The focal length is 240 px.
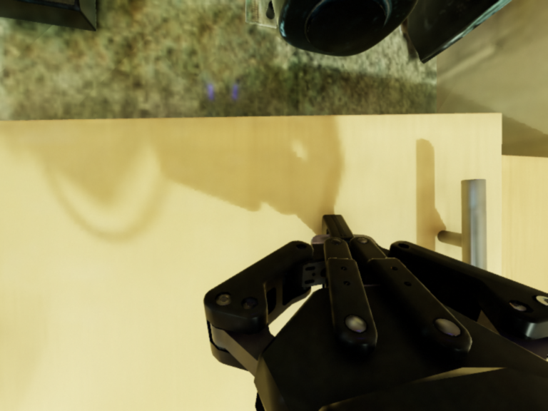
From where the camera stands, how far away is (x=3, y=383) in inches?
6.81

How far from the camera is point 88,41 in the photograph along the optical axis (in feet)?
1.445

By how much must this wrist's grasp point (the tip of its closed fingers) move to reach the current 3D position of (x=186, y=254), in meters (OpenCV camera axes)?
(-0.104, 0.020, 0.003)

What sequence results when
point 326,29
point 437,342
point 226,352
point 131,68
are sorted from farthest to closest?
point 131,68
point 326,29
point 226,352
point 437,342

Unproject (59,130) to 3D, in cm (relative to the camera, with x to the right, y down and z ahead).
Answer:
(-15.3, -5.3, 17.0)

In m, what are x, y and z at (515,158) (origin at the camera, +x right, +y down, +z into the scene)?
(0.338, -0.066, 0.332)

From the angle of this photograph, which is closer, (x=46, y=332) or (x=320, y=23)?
(x=46, y=332)

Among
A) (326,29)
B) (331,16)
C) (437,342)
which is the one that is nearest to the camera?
(437,342)

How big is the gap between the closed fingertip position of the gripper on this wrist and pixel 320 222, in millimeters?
8

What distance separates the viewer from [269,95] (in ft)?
1.764

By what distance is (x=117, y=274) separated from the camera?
172mm

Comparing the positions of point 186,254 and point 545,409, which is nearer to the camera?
point 545,409

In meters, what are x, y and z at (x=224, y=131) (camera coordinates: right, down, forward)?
(-0.036, -0.053, 0.171)

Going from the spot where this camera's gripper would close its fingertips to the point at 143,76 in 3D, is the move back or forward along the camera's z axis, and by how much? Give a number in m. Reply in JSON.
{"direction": "forward", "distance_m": 0.297}

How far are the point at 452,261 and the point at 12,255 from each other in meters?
0.276

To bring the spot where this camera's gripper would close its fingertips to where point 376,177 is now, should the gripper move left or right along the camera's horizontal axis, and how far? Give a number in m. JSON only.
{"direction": "right", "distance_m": 0.034}

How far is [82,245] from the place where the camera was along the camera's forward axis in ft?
0.563

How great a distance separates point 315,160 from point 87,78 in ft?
1.662

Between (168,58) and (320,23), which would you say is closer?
(320,23)

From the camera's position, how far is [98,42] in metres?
0.445

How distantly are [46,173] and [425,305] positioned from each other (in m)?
0.238

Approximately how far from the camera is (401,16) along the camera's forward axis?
1.377 feet

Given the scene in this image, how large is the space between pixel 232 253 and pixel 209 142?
3.24 inches

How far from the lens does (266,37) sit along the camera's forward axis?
1.750 ft

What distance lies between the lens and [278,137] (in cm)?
17.1

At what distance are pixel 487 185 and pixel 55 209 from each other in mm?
314

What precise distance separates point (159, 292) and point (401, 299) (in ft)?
0.525
